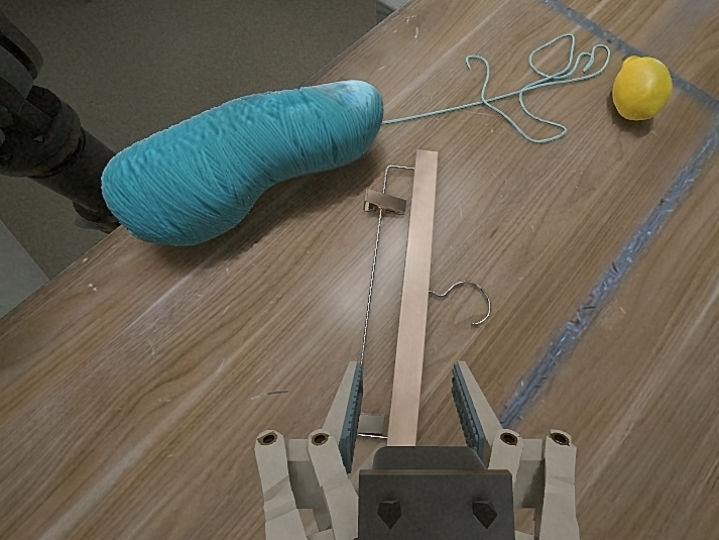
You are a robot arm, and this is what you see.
(1) Tell me whether the yellow lemon seen at (646,98) is closer to the camera than the spot at (4,95). Yes or no?
Solution: Yes.
(2) What's the distance to the wooden hanger bar seen at (404,390) from the camera position? Measure in inches.
Solution: 11.9
(3) Estimate how far the yellow lemon seen at (646,98) lies from the blue yarn seen at (165,175) in the physical scene. Measure in inches.
Solution: 20.8
